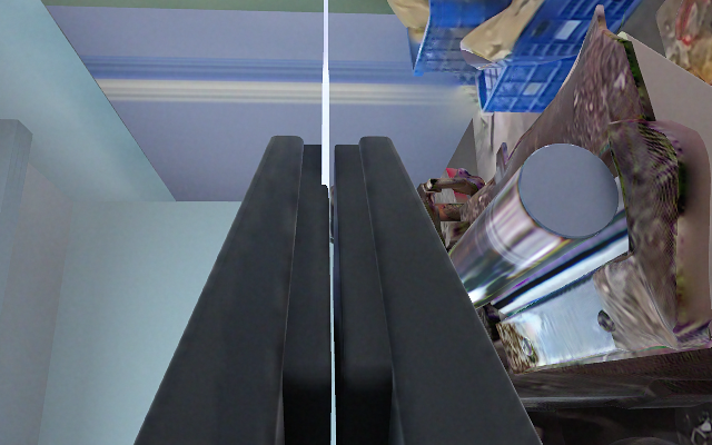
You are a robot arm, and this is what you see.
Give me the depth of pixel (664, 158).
The camera is 7.3 in from pixel (664, 158).

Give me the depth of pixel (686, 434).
The camera is 15.3 in from pixel (686, 434).

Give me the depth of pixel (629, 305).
The camera is 8.0 in from pixel (629, 305).

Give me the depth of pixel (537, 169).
The camera is 7.9 in from pixel (537, 169).

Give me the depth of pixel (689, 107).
The camera is 8.0 in from pixel (689, 107).

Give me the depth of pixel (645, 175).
The camera is 7.4 in from pixel (645, 175).

